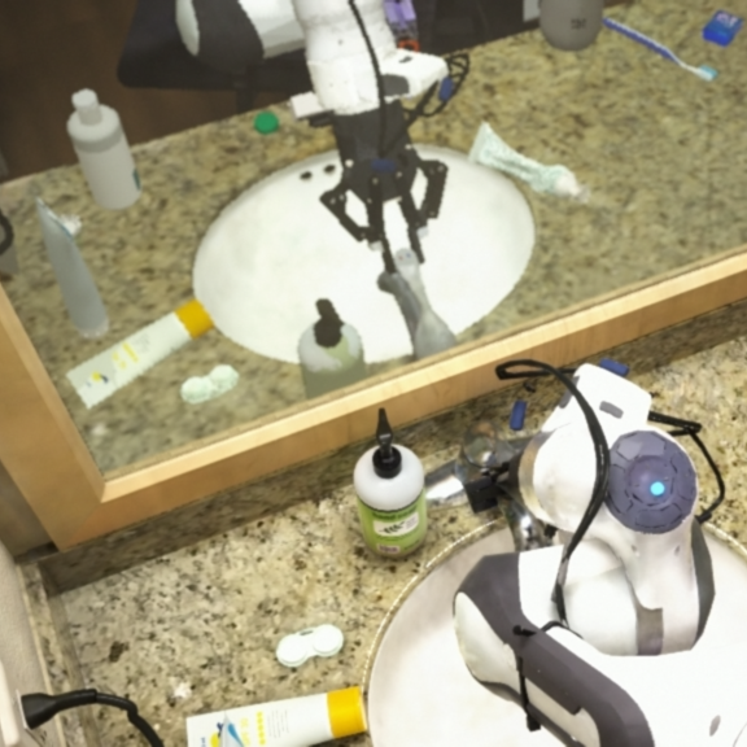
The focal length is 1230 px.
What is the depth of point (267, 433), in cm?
116.3
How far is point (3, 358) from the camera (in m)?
0.923
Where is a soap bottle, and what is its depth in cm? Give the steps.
Position in the image: (402, 523)
Endpoints: (358, 503), (425, 498)
Size in the image = sqrt((425 - 358)^2 + (503 - 498)^2) = 67 px
Real size ≈ 6.4 cm
Distance = focal length * real size / size in the image = 1230 * 6.4 / 67 = 117.5 cm
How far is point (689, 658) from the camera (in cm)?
69.4
